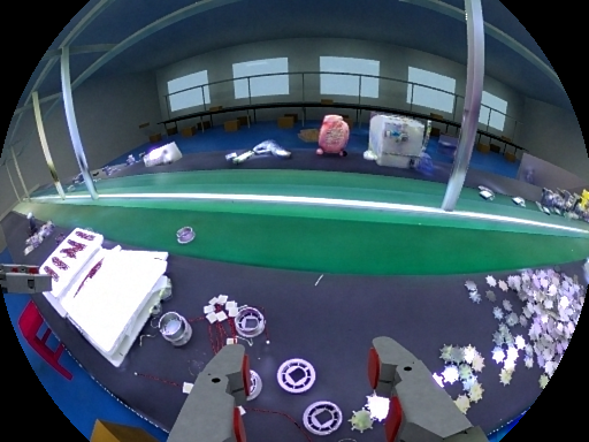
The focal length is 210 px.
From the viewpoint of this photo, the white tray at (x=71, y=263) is 35 cm away.
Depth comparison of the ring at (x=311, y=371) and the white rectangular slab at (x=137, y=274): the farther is the white rectangular slab.
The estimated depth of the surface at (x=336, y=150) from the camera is 110 cm.
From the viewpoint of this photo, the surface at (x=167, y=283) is 40 cm away.
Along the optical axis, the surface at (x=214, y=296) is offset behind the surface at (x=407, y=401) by 34 cm.
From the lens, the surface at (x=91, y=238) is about 44 cm away.
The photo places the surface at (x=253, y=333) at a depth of 33 cm.
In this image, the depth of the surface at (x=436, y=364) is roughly 25 cm.
